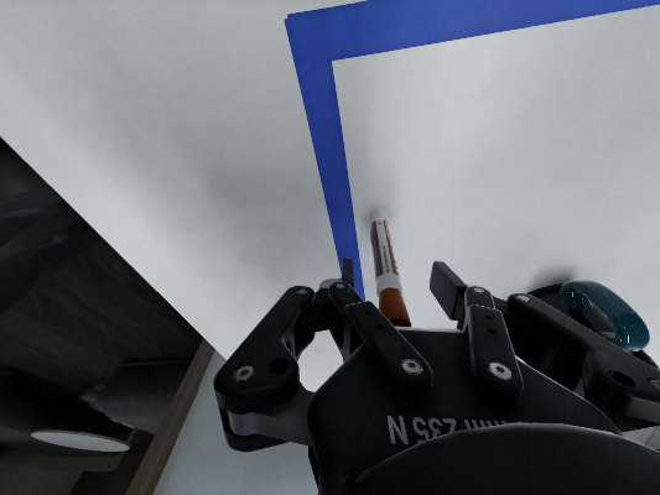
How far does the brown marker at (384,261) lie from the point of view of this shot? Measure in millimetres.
162
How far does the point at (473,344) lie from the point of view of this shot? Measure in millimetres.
77
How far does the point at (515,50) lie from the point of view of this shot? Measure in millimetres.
138
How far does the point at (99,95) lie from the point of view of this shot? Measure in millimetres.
176
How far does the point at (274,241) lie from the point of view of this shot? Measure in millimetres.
251
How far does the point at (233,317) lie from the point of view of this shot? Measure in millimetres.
347
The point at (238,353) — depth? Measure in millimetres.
79
